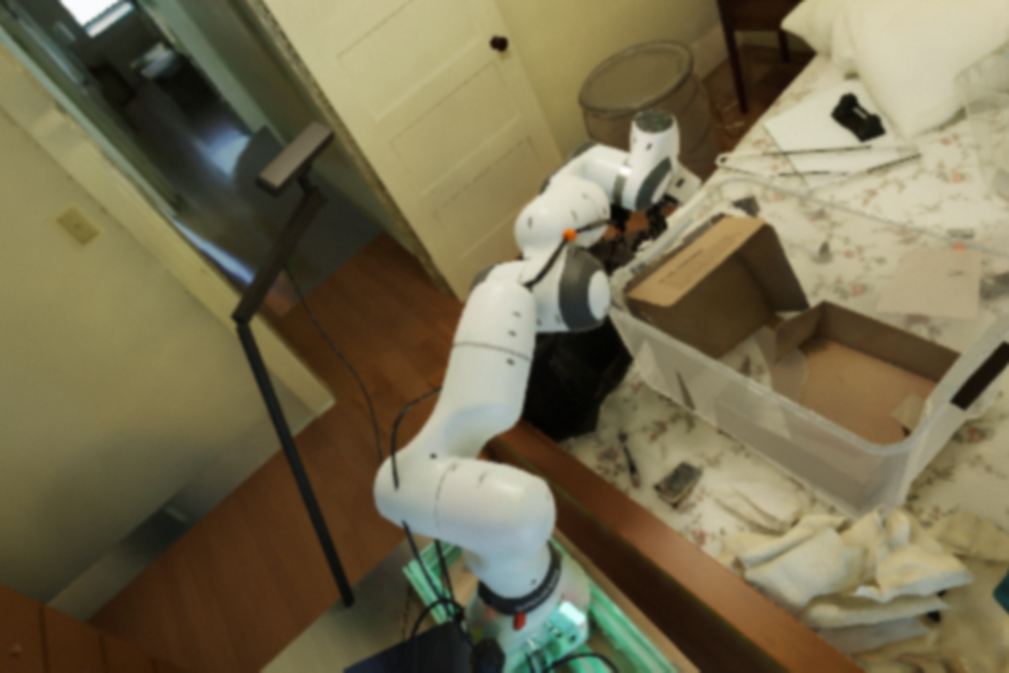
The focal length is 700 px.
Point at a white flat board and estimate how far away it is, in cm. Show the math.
Position in the image: (800, 121)
Edge pixels: (794, 149), (877, 108)
Apparent span = sqrt((877 - 794)^2 + (149 - 108)^2) = 93 px
Actual span: about 20.4 cm
Distance = focal length * actual span / apparent span = 700 * 20.4 / 93 = 153.5 cm
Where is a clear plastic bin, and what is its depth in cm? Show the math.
Position in the image: (960, 293)
Edge pixels: (736, 440), (882, 215)
Apparent span = sqrt((882 - 736)^2 + (440 - 215)^2) = 268 px
Actual span: about 43.2 cm
Distance = focal length * actual span / apparent span = 700 * 43.2 / 268 = 112.8 cm
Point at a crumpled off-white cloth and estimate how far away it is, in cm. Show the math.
Position in the image: (773, 516)
Edge pixels: (722, 483), (795, 519)
Apparent span = sqrt((795 - 722)^2 + (519 - 483)^2) = 81 px
Actual span: about 13.2 cm
Distance = focal length * actual span / apparent span = 700 * 13.2 / 81 = 114.1 cm
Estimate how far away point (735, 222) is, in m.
1.280
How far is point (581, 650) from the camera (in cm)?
106.9
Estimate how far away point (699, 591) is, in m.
0.981
